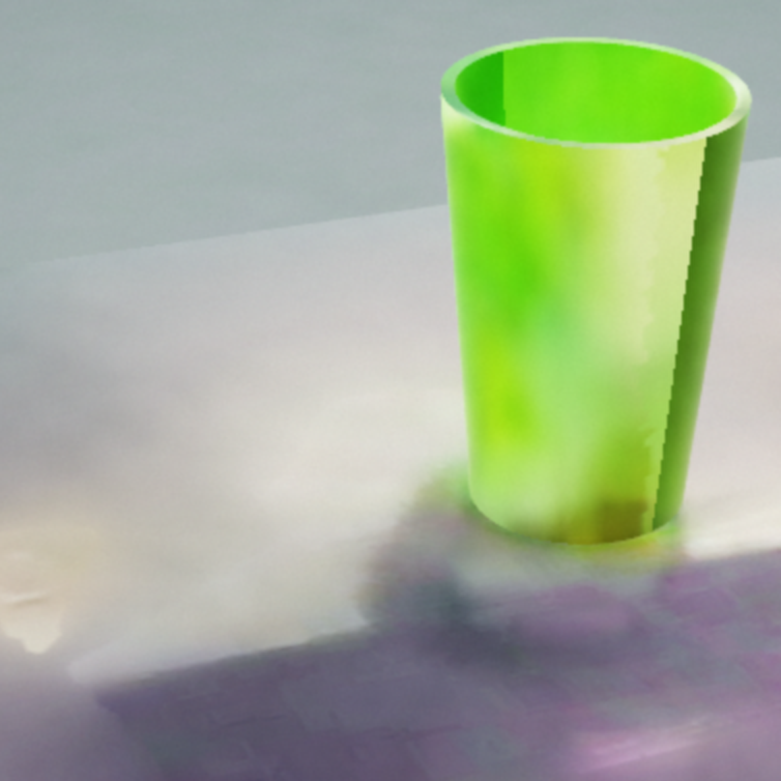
Measure the width of the green container from the image. Close to 0.08 m.
Looking at this picture, how long is the green container? Maybe 0.15 m.
